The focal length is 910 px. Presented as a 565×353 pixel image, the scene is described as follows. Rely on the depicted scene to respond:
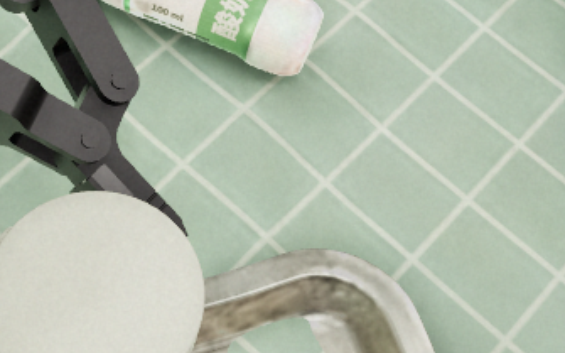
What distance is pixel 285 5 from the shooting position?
37.5cm

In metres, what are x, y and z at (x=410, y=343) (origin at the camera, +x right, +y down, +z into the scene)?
(0.046, 0.061, 0.340)

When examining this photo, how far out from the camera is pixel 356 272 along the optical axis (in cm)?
35.0

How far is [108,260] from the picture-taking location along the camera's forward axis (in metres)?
0.217

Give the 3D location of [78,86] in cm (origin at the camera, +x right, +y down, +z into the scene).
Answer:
(-6.0, -2.6, 26.0)

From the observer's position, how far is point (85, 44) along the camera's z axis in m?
0.243

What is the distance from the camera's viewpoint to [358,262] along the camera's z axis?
1.155ft

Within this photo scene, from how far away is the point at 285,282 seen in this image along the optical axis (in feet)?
1.130

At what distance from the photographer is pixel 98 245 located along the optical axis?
0.218 metres

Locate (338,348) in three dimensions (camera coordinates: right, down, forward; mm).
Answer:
(21, 66, 351)

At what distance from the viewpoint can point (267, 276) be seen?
34.4 cm

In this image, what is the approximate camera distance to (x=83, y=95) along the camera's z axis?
0.250 metres
